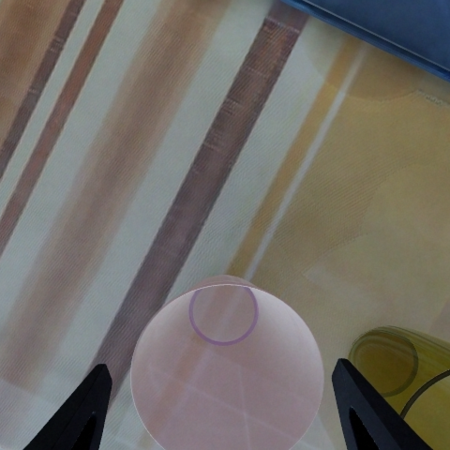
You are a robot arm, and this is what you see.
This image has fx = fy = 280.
How far does the pink plastic cup near <239, 398> sit to either side of the jaws? Tell me briefly.
Something like 0.009 meters to the right.
Could you tell me how far to the left or right the spot at pixel <368, 7> is from the fingers? Tell me briefly.
Around 0.091 meters to the right.
how much left or right till im lined up with the spot at pixel <304, 8>
Tell me briefly.
0.048 meters to the right, approximately.
Along the approach direction, how far is the pink plastic cup near <239, 398> past the fingertips? Tell me briefly.
0.008 meters along the approach axis.
Along the approach direction, how far must the gripper still advance to reach the spot at pixel <304, 8>? Tell me briefly.
0.140 meters forward.
From the tips of the fingers, how far forward along the approach axis is the spot at pixel <368, 7>? Tell me briefly.
Still 0.155 meters.
